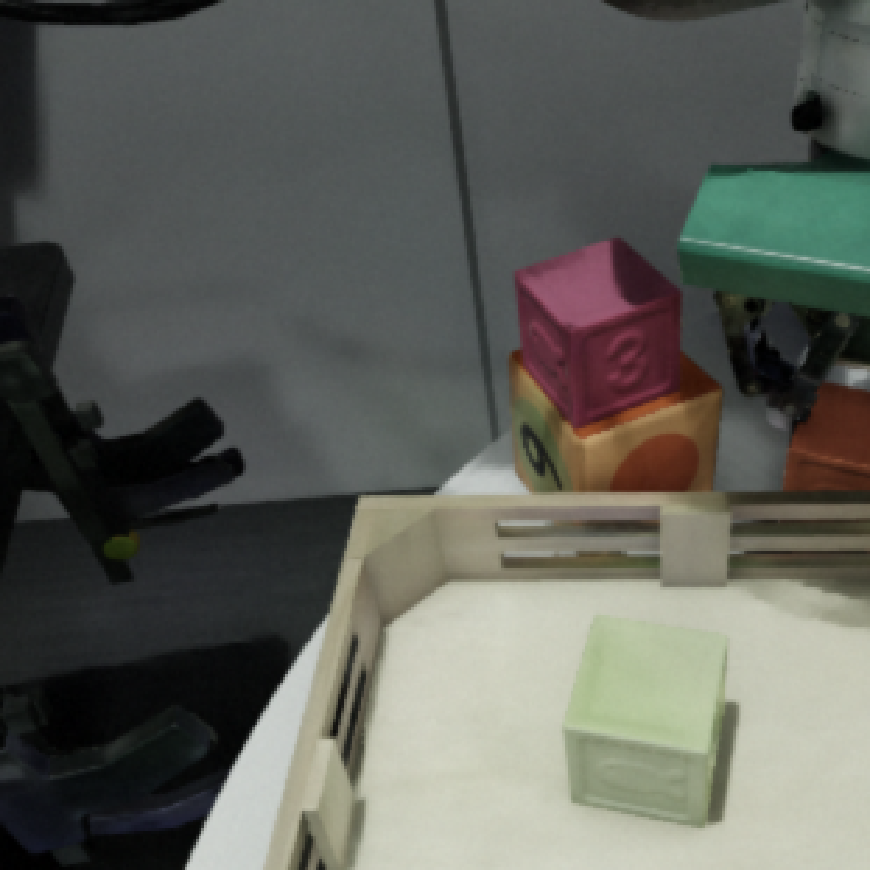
Range to the pink block near (574, 303)?
44.4 cm

Can I get the width of the light green block near (669, 686)?
5.8 cm

How far off is the light green block near (669, 686) from whoever took this picture?
39.3 cm

